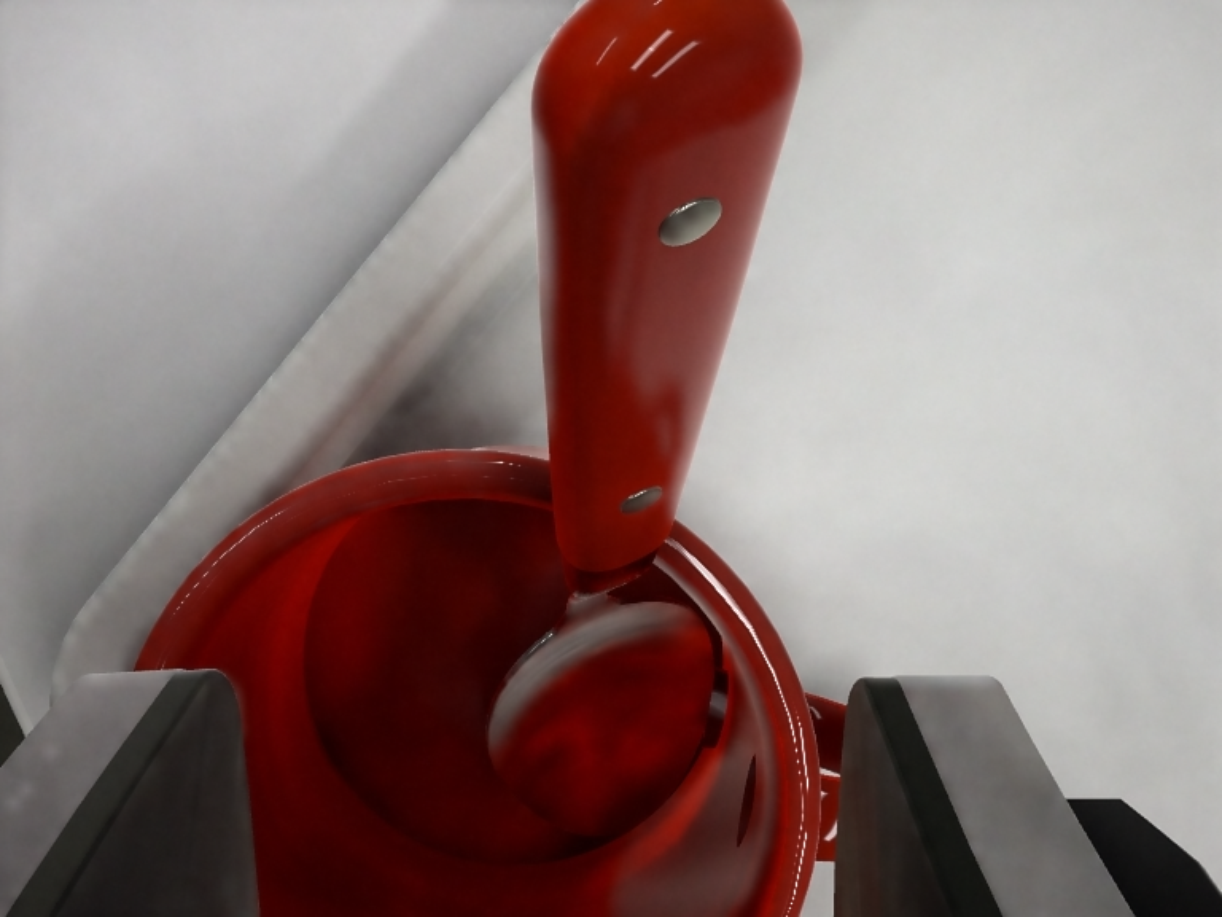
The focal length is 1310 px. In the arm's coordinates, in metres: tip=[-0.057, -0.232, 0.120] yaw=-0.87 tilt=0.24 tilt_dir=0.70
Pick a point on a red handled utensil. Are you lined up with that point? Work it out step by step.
Red handled utensil: at (700, 97)
Going straight down, the gripper lands at: (583, 558)
Error right in the picture ≈ 0.009 m
Error up in the picture ≈ 0.041 m
Picture right, in the arm's axes = (cos(yaw), sin(yaw)) = (cos(-0.87), sin(-0.87)) = (0.645, -0.764)
Picture up, in the arm's axes = (-sin(yaw), cos(yaw)) = (0.764, 0.645)
Move = error right * picture right + error up * picture up = 0.009 * (0.645, -0.764) + 0.041 * (0.764, 0.645) = (0.037, 0.020) m
Target = tip + move = (-0.057, -0.232) + (0.037, 0.020) = (-0.020, -0.212) m
Length of the move = sqrt(0.037^2 + 0.020^2) = 0.042 m
Lined up (within 0.02 m)? 0.042 >= 0.02, so no
